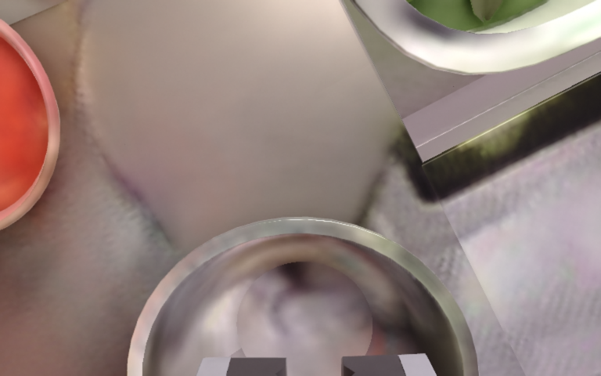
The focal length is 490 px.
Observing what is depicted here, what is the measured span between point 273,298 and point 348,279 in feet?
0.119

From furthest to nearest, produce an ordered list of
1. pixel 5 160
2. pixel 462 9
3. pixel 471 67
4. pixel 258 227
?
pixel 462 9, pixel 471 67, pixel 5 160, pixel 258 227

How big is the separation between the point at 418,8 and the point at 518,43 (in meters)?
0.070

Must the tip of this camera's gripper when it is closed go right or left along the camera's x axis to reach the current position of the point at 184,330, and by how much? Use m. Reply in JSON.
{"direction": "left", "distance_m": 0.052}

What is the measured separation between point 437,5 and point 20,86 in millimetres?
205

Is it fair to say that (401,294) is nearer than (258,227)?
No

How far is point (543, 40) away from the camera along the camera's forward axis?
0.702ft

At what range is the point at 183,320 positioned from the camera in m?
0.208

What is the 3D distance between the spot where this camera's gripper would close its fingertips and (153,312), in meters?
0.105

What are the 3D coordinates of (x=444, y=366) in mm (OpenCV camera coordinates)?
(57, 71, 195)

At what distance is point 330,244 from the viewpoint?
8.44 inches

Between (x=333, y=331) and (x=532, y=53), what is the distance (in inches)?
6.06

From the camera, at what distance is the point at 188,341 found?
21.6cm

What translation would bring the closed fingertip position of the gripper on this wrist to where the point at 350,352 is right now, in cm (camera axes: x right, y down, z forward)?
(2.1, 4.1, 14.4)

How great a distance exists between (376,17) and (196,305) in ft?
0.484

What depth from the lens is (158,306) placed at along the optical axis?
17.8cm

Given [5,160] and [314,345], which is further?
[314,345]

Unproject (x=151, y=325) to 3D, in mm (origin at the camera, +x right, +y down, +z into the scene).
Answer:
(-54, 50, 180)

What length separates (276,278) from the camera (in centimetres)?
22.9

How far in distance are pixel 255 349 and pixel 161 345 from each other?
5.4cm

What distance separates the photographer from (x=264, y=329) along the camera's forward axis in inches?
9.18

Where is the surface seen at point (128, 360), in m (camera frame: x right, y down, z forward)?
(-0.064, 0.064, 0.182)

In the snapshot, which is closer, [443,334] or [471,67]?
[443,334]

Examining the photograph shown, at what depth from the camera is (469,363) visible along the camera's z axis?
0.584ft

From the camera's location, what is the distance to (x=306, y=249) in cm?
21.9

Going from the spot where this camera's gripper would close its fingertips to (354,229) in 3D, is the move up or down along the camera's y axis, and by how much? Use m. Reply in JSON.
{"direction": "up", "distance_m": 0.022}

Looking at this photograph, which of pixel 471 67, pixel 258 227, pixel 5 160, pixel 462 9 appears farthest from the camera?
pixel 462 9
